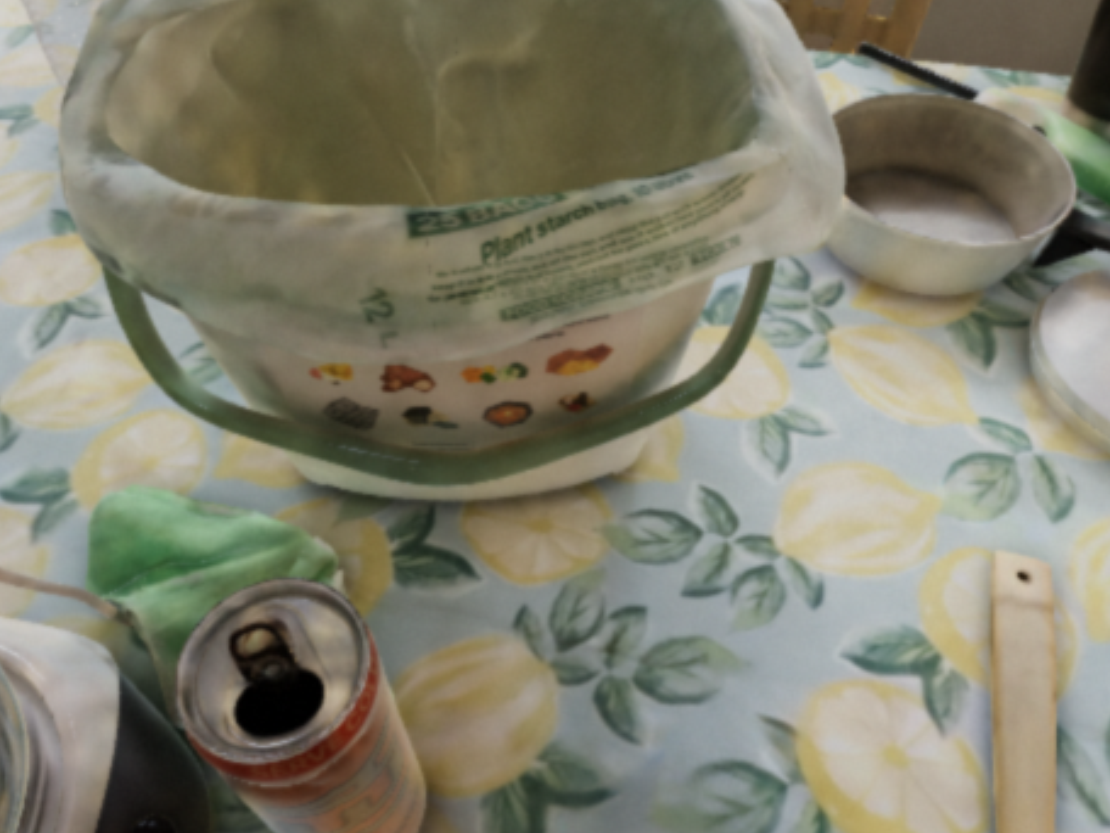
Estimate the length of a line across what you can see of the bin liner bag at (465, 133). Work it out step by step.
Physical size ≈ 29.3 cm
Edge pixels: (58, 156), (830, 113)
Size in pixels = √((830 - 58)² + (156 - 113)²) = 773 px
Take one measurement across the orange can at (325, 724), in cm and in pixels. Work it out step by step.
Physical size ≈ 5.7 cm
Edge pixels: (212, 766), (394, 700)
Size in pixels = √((394 - 212)² + (766 - 700)²) = 194 px
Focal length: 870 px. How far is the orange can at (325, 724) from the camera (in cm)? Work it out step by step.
Distance from the camera = focal length × physical size / size in pixels = 870 × 5.7 / 194 = 25.6 cm
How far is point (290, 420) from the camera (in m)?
0.410
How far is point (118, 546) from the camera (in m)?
0.422
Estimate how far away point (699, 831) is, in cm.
36.1
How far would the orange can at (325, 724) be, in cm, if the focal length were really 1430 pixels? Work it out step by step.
Distance from the camera = focal length × physical size / size in pixels = 1430 × 5.7 / 194 = 42.0 cm
